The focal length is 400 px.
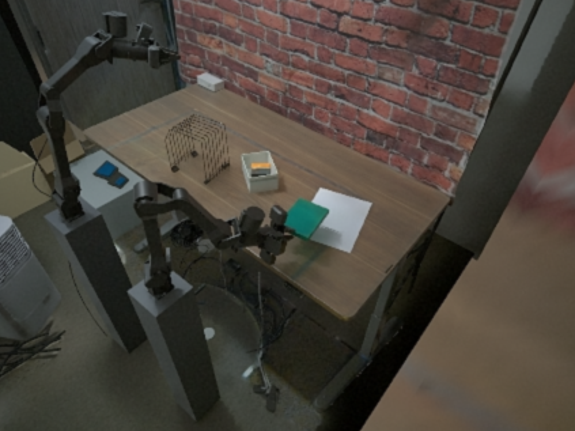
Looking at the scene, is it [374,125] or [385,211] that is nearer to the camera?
[385,211]

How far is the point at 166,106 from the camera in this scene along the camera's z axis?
204.3 cm

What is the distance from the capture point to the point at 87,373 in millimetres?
1951

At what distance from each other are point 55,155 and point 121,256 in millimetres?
1263

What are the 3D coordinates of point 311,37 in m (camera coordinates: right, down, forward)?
(0.101, -0.730, 1.645)

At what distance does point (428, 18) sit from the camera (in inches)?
51.67

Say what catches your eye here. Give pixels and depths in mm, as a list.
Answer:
- white power outlet box (214, 84): 2129 mm

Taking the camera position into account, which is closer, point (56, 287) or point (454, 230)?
point (56, 287)

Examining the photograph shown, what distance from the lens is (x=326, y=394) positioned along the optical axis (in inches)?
72.83

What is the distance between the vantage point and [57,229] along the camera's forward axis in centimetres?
143.4

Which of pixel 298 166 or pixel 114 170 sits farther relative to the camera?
pixel 114 170

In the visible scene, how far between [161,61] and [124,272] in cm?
89.2

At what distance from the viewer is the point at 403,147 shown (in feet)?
5.399

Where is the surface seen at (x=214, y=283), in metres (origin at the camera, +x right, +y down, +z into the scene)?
(-0.421, 0.391, 2.331)

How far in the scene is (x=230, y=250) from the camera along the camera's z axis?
98.77 inches

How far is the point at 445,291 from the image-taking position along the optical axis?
230.9cm

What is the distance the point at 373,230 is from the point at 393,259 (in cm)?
14.3

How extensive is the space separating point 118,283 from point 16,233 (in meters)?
0.577
